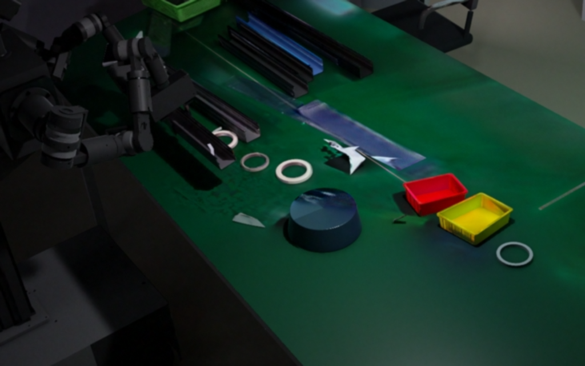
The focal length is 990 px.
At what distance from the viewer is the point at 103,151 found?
270.6 cm

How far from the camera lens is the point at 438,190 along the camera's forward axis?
280.9 centimetres

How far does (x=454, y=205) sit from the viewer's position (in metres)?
2.69

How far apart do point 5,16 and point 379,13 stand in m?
2.10

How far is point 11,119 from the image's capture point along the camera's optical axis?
2694 mm

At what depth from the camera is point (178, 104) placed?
2963 millimetres

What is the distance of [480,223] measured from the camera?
8.800ft

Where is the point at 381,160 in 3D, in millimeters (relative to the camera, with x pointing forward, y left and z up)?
(2955, -265, 67)

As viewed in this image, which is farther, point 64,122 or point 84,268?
point 84,268

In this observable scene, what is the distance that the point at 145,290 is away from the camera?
10.801 ft

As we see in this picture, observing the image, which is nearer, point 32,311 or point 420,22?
point 32,311

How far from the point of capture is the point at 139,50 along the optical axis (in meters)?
2.81

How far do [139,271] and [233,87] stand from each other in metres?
0.70

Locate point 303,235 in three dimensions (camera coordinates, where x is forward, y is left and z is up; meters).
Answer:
(2.646, -0.028, -0.140)

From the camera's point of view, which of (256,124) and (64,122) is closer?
(64,122)

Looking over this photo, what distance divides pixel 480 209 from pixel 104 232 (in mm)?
1466

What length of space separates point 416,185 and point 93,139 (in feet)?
2.97
